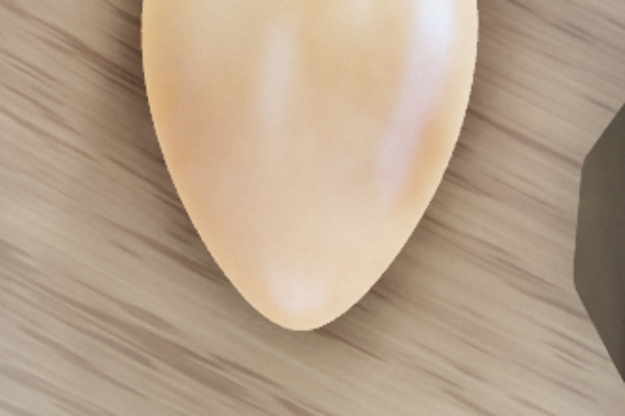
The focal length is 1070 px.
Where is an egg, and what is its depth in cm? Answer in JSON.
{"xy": [295, 90], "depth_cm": 8.6}
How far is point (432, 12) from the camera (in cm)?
8.9
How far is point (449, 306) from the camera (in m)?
0.11
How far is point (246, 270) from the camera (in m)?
0.10
